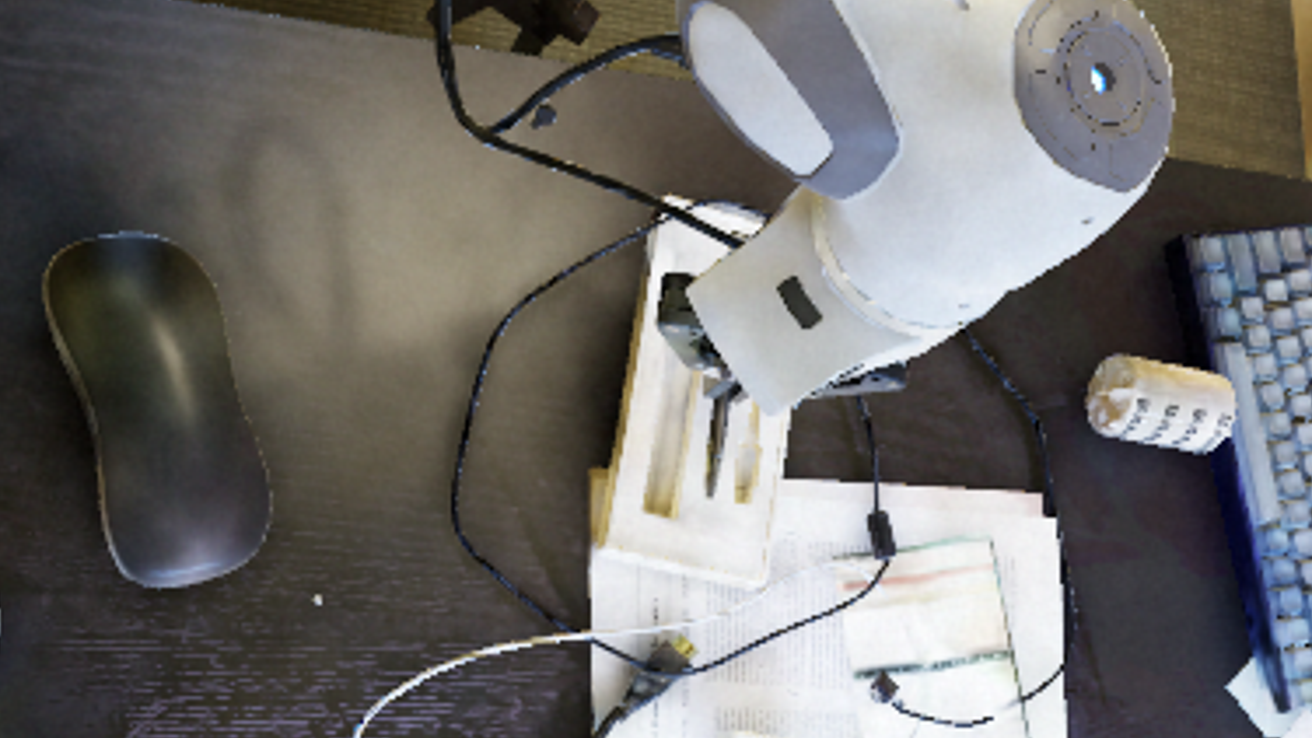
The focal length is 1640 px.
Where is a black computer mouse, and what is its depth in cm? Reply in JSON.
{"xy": [176, 369], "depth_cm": 75.9}
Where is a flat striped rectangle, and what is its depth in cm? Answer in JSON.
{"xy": [956, 648], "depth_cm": 92.4}
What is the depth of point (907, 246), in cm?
59.2
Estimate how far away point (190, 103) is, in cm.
83.9
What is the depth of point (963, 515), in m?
0.956
